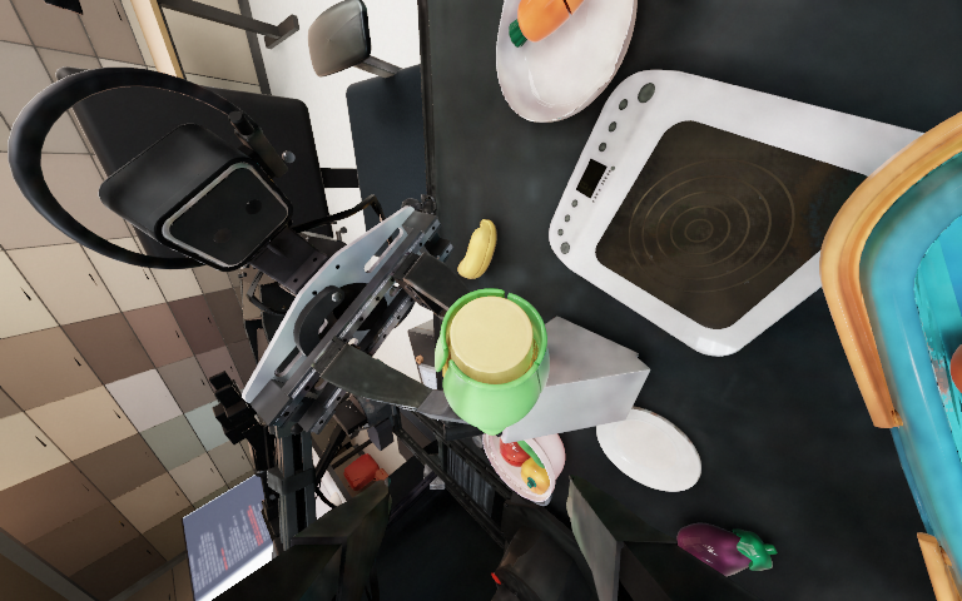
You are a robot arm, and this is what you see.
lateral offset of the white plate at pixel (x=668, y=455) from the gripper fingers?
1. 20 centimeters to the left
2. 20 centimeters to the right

2.

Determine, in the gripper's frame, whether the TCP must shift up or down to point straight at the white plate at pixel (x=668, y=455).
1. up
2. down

2.

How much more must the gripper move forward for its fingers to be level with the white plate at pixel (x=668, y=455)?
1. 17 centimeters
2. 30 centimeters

1.

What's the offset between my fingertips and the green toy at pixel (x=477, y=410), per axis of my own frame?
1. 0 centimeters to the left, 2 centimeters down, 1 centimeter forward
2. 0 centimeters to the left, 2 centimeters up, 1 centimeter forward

2.

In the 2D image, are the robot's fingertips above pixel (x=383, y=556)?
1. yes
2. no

1.

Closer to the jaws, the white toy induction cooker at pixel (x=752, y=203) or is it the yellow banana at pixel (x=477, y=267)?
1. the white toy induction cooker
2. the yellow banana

1.

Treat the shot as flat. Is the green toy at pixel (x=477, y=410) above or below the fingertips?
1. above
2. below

1.

